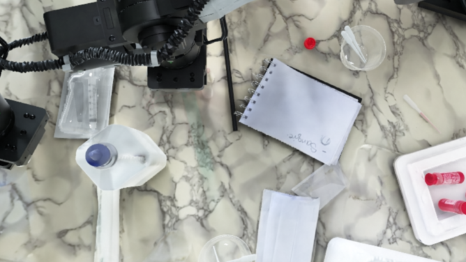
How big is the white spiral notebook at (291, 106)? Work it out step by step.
Real size ~ 15.6 cm
Edges: (256, 90), (349, 133)
Size in pixels = sqrt((349 - 256)**2 + (133 - 90)**2) = 102 px
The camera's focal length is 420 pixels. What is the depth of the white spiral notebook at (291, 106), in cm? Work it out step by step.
Distance = focal length * real size / size in pixels = 420 * 15.6 / 102 = 64.2 cm
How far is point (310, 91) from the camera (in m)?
0.643
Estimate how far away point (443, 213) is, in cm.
65.1
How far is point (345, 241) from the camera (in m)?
0.570
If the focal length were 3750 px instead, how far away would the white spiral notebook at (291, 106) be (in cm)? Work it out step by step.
Distance = focal length * real size / size in pixels = 3750 * 15.6 / 102 = 573.5 cm
